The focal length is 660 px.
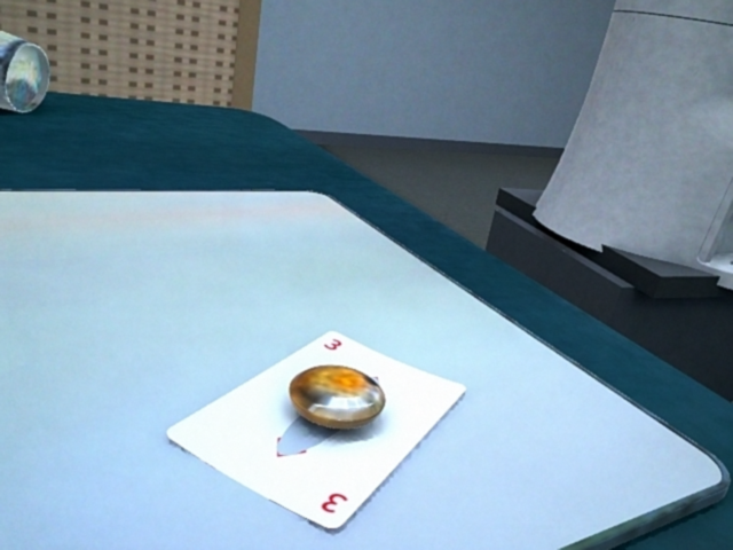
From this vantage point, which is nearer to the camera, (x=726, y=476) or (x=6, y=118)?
(x=726, y=476)

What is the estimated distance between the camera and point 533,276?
457 millimetres

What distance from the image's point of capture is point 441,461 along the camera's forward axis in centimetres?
19.1

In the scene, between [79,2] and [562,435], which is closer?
[562,435]

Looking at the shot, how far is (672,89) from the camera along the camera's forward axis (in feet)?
1.251

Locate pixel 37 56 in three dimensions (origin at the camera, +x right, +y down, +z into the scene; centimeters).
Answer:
(-27.1, -17.9, 54.0)

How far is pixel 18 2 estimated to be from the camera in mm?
793

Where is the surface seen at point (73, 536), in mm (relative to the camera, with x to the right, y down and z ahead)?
(-65, 58, 145)

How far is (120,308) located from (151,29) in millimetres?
760

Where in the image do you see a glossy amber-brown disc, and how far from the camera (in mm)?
(344, 387), 197 mm

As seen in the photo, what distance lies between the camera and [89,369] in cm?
20.5

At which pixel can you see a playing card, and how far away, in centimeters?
(227, 430), 18.7 centimeters

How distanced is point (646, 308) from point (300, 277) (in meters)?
0.223

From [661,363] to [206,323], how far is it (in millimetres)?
196

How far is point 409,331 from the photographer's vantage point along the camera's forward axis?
0.872 feet

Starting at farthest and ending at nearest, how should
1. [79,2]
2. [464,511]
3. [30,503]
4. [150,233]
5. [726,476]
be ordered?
[79,2], [150,233], [726,476], [464,511], [30,503]

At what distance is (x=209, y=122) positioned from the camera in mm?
623

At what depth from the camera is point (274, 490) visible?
0.552 ft

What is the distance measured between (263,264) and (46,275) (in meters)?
0.092
